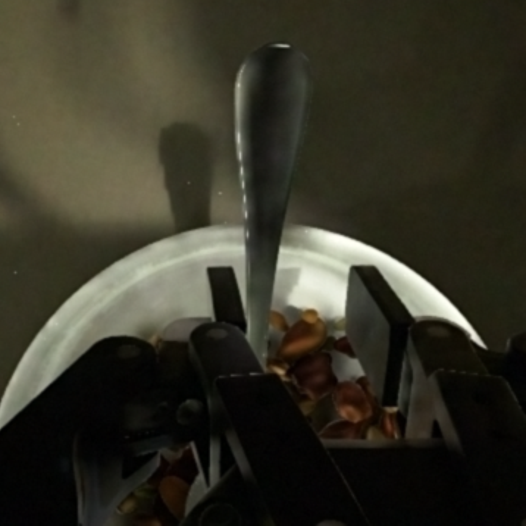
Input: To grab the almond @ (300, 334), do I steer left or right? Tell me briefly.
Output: Looks like right.
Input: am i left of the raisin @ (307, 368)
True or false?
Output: true
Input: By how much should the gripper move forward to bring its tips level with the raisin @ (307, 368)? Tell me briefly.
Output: 0.037 m or so.
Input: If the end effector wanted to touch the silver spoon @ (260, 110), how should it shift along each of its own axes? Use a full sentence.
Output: The gripper should go 0.009 m to the left, 0.052 m up and 0.008 m forward.
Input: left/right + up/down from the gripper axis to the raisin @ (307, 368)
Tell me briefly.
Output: Go 0.017 m to the right and 0.048 m down.
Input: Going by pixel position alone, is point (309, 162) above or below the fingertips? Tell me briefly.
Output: Point (309, 162) appears above the fingertips in the picture.
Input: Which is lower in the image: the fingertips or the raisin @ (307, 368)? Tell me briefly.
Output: In the image, the raisin @ (307, 368) appears lower than the fingertips.
